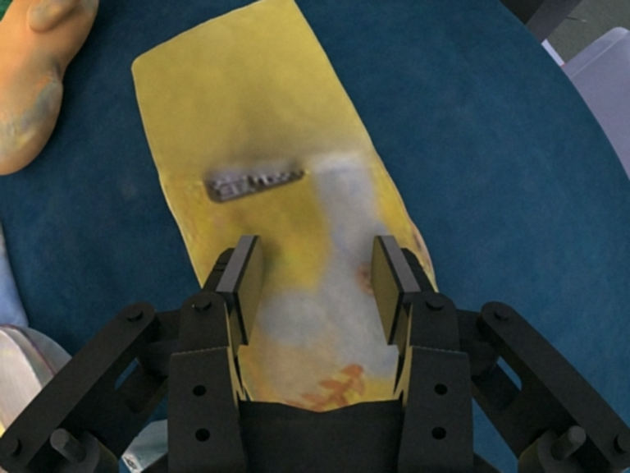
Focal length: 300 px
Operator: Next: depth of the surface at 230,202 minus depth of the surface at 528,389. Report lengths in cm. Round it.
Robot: It's 7 cm deeper.
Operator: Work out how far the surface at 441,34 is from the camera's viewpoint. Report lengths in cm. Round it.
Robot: Around 17 cm.
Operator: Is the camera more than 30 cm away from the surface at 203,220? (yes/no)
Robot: no
